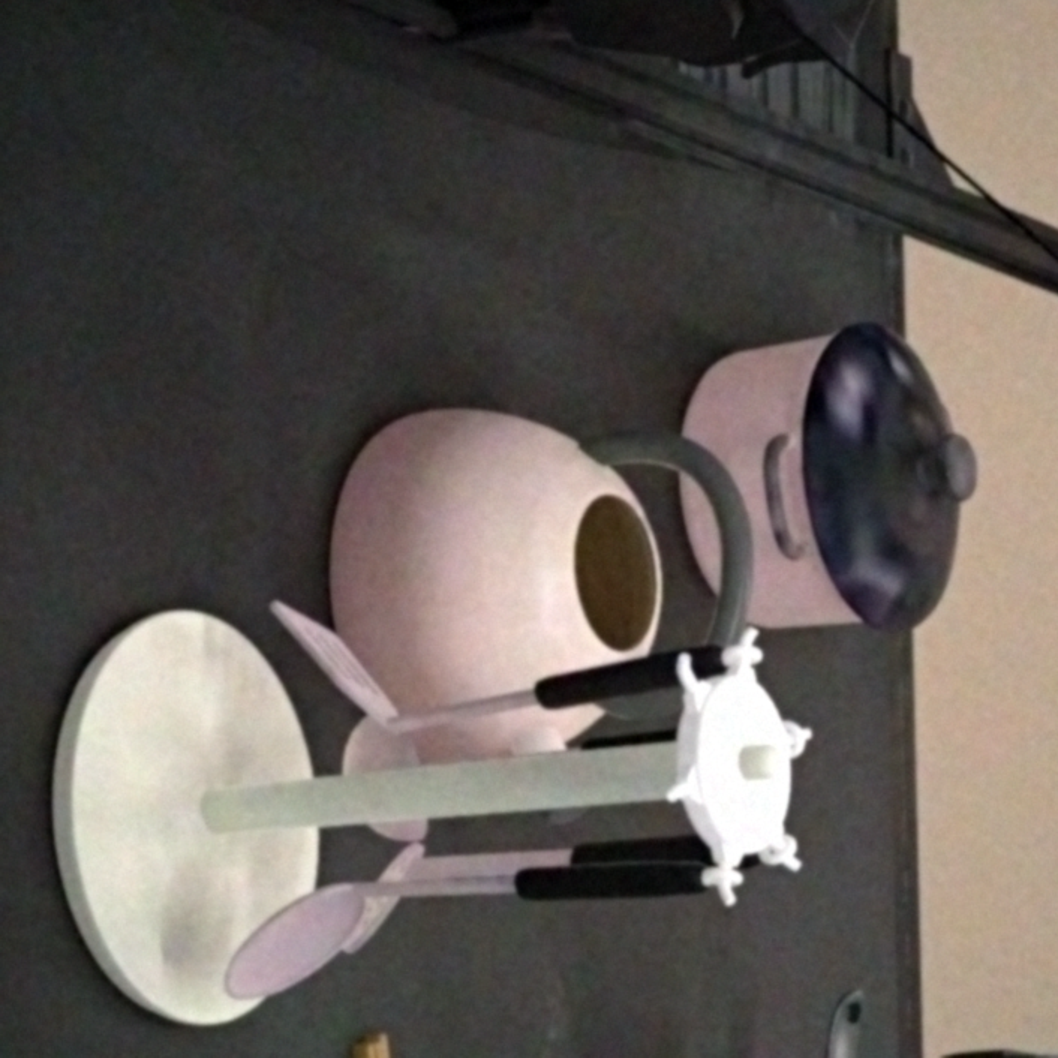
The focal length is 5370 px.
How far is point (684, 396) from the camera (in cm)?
195.9
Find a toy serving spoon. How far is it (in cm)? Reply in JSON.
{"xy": [325, 916], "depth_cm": 162.4}
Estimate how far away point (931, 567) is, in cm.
195.8
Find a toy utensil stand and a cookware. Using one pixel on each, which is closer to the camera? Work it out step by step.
Toy utensil stand: pixel (234, 793), depth ≈ 164.2 cm
Cookware: pixel (868, 498), depth ≈ 192.3 cm
Comparison: 164.2 < 192.3
Closer: toy utensil stand
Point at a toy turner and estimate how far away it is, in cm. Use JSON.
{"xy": [628, 678], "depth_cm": 158.4}
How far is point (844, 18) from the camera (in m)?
1.780
